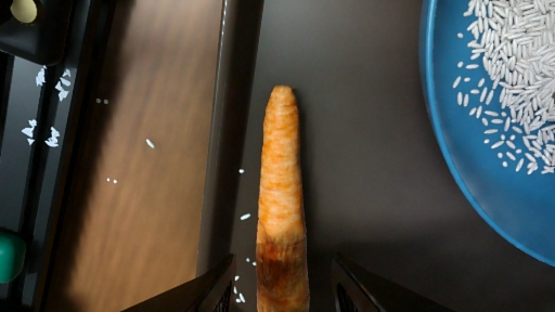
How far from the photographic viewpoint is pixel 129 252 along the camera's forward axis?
193 millimetres

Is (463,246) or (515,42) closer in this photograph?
(515,42)

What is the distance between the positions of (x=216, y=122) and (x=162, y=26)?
52 mm

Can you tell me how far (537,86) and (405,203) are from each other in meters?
0.079

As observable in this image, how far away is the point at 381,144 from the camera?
16.8 centimetres

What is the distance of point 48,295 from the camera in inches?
7.67

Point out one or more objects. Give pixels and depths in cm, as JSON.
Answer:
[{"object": "blue plate", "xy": [505, 199], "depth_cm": 15.5}, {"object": "orange carrot", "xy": [281, 236], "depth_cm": 15.8}]

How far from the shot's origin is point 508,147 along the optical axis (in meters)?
0.165

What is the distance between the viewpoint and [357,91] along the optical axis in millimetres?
160

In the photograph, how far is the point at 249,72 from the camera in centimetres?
15.5

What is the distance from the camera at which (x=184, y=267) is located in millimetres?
196

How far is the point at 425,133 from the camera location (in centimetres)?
16.7

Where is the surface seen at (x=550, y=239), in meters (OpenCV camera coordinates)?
(0.115, 0.036, 0.144)

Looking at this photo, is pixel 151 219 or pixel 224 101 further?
pixel 151 219

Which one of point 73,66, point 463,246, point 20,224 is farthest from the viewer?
point 463,246

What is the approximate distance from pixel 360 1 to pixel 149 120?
11.3 cm

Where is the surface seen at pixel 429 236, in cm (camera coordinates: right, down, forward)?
(8.3, 4.4, 18.5)

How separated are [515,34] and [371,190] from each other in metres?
0.093
